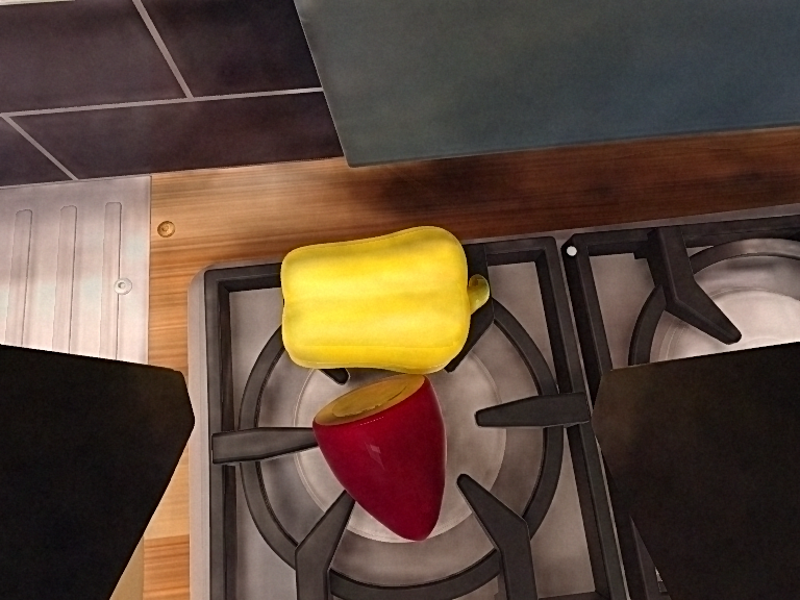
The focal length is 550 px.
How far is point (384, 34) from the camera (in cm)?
12.9
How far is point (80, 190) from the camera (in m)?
0.239
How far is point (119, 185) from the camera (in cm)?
23.9
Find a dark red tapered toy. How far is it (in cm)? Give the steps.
Pixel: (388, 422)
Edge pixels: (363, 385), (425, 539)
Size in pixels = sqrt((425 - 363)^2 + (539 - 385)^2) = 166 px
Real size: about 5.1 cm
Distance = focal length * real size / size in pixels = 550 * 5.1 / 166 = 16.9 cm
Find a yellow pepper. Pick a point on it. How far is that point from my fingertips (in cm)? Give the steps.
Where the fingertips would meet: at (393, 394), depth: about 9.3 cm
Yellow pepper: at (424, 296), depth: about 15.5 cm
Forward = object depth - fingertip depth = 15.5 - 9.3 = 6.2 cm
Right of the fingertips: about 0.8 cm
Down from the fingertips: about -1.7 cm
Straight-line distance = sqrt(forward^2 + right^2 + down^2) = sqrt(6.2^2 + 0.8^2 + (-1.7)^2) = 6.5 cm
